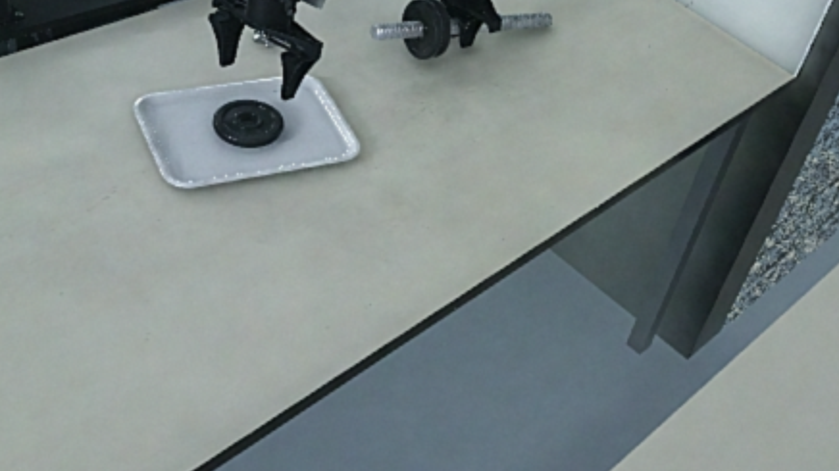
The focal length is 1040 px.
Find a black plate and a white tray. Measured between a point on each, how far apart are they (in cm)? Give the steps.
Black plate: at (266, 131), depth: about 139.9 cm
White tray: at (172, 123), depth: about 139.1 cm
Offset in the image plane: about 12.5 cm
Depth offset = 139.9 - 139.1 = 0.8 cm
Straight-line distance = sqrt(offset in the image plane^2 + depth offset^2) = sqrt(12.5^2 + 0.8^2) = 12.5 cm
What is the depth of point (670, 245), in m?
2.114
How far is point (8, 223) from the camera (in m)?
1.212
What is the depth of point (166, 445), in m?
1.051
